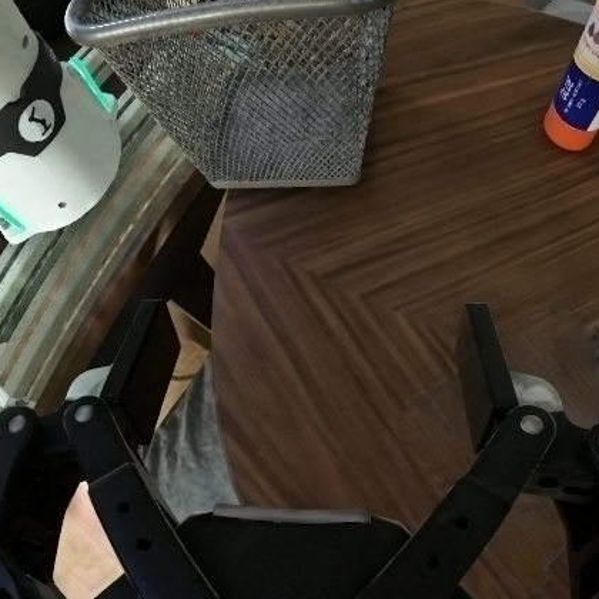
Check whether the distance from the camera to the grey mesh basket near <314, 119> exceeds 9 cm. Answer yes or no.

Yes

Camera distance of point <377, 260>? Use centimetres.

19.0 cm

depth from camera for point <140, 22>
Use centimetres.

9.9 cm

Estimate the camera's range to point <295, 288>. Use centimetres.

19.1 cm

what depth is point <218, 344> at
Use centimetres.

18.8 cm

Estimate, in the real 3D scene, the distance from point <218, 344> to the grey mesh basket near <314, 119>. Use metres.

0.095 m

